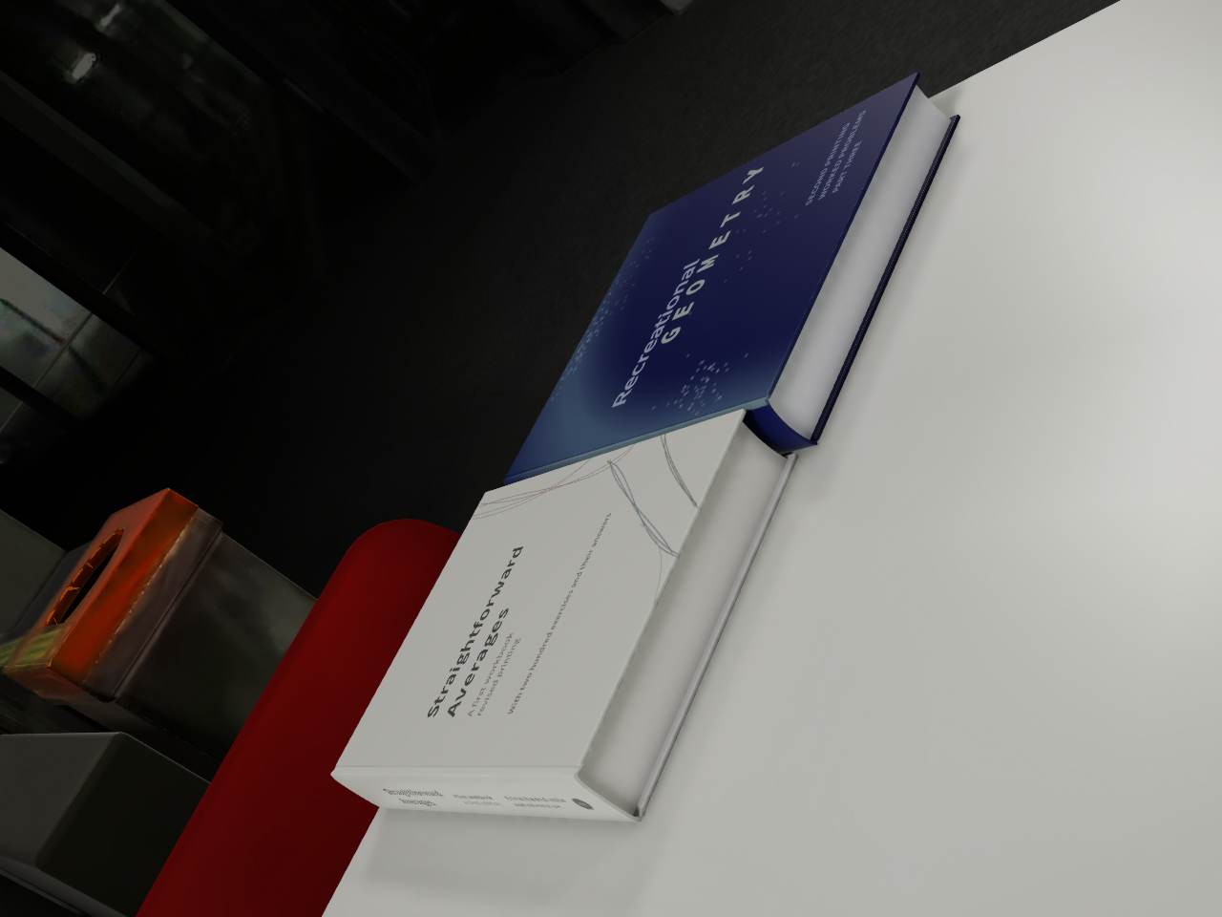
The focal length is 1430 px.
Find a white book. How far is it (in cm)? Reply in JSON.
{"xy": [622, 559], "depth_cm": 62.6}
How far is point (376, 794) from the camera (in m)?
0.721
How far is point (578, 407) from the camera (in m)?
0.790
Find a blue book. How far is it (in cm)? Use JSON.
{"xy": [751, 315], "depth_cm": 68.5}
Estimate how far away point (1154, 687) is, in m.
0.402
